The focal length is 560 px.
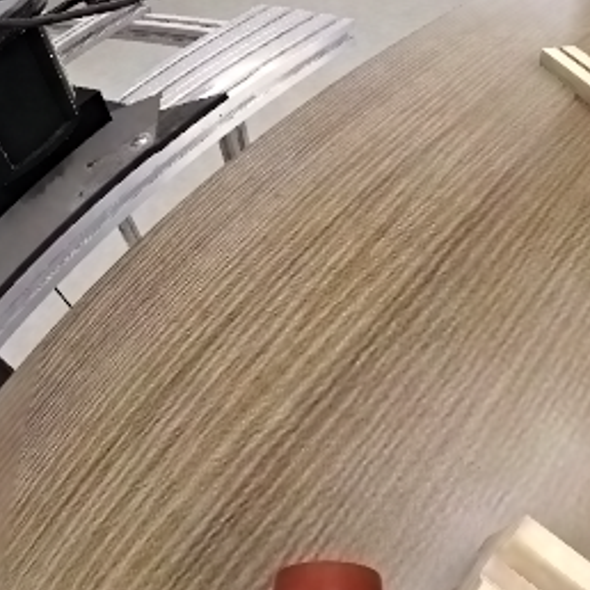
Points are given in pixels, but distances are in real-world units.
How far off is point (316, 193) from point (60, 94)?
0.443ft

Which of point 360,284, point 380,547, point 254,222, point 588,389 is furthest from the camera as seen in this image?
point 254,222

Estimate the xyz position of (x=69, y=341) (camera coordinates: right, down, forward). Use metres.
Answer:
(-0.086, 0.014, 0.204)

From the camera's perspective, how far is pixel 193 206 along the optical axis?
0.239 m

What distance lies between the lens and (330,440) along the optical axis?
0.163 meters

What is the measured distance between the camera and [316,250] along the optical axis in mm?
212

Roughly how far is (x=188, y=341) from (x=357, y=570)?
114 mm

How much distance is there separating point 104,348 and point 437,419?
12.1cm

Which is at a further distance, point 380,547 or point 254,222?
point 254,222

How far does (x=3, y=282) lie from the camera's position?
0.738 feet

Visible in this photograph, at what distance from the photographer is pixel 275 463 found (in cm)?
16.1

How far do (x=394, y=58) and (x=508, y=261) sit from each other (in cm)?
16.3

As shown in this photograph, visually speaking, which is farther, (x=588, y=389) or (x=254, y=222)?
(x=254, y=222)

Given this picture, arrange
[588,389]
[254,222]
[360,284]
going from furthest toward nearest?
[254,222]
[360,284]
[588,389]

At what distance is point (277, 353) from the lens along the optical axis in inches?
7.30

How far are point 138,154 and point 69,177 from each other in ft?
0.118

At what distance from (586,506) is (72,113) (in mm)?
275

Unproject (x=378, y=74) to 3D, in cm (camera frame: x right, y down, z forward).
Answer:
(4.1, -12.2, 29.0)

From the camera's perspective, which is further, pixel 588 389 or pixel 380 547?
pixel 588 389

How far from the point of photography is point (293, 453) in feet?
0.532

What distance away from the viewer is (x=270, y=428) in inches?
6.63

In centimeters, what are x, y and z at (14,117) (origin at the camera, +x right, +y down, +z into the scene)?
(-12.7, -8.9, 23.2)

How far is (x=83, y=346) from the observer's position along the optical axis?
20.2cm
